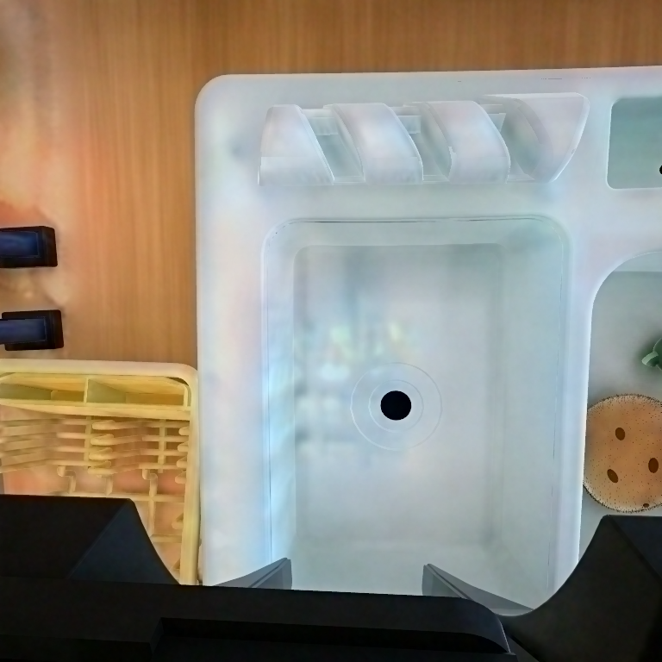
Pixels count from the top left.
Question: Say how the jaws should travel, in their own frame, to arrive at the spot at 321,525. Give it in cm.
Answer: Left: 1.9cm; down: 5.7cm; forward: 7.5cm

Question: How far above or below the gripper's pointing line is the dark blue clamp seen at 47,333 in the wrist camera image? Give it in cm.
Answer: Up: 3.7cm

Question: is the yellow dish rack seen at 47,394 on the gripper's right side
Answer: No

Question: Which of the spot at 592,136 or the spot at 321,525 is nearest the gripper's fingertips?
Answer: The spot at 321,525

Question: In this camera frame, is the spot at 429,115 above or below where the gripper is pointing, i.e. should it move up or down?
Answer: Up

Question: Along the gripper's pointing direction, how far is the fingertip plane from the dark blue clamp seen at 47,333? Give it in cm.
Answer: 12.3cm

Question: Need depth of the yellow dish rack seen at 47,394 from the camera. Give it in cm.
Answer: 26.4cm

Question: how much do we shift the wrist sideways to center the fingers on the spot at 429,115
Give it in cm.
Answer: Right: 2.2cm

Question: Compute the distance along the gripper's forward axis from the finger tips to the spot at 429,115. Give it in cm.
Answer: 6.0cm

